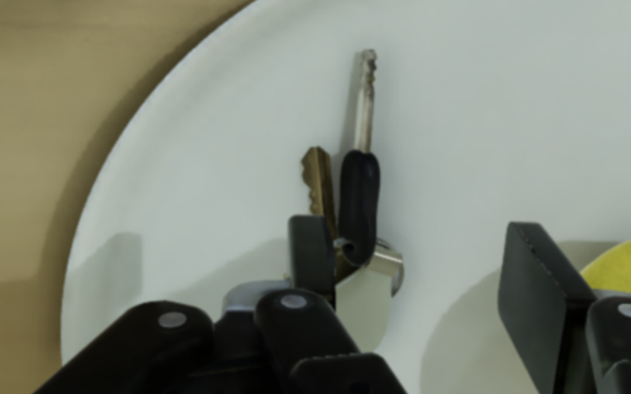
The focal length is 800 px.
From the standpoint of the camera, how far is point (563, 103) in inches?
8.87

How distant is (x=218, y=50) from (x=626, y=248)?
120 mm

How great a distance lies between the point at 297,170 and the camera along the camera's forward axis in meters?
0.232

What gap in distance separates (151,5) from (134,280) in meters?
0.083

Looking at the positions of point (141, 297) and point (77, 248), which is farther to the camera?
point (141, 297)

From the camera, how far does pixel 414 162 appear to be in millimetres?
232

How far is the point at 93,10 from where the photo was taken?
0.222 m

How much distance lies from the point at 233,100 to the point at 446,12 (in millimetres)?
64

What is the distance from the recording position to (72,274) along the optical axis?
0.230 meters

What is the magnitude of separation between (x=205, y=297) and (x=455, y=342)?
0.260 feet

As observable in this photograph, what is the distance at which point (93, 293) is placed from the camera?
240 mm

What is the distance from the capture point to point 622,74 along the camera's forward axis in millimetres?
222

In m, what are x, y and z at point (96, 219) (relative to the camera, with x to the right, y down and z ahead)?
(-0.062, 0.006, 0.226)

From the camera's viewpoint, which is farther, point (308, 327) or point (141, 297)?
point (141, 297)

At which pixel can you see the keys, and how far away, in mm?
[356, 224], 225 mm

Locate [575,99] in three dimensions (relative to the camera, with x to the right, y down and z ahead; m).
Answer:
(0.073, -0.027, 0.225)

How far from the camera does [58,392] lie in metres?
0.099
